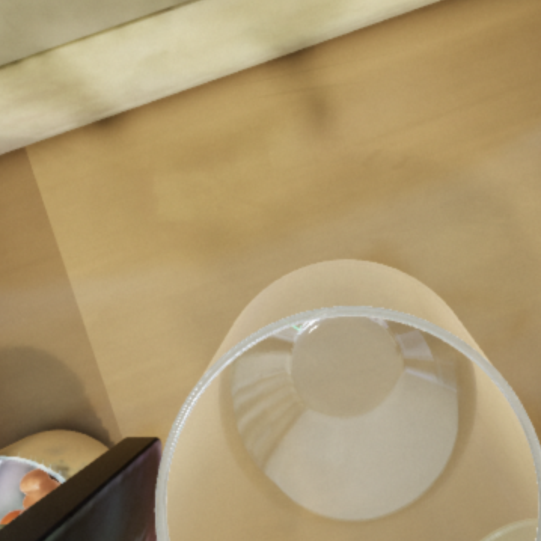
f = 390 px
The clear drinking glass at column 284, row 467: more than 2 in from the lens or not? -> Yes
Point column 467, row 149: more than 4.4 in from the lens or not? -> Yes
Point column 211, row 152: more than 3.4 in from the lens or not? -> Yes
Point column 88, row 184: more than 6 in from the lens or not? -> Yes
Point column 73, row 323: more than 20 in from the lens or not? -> No
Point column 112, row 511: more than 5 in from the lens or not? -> No
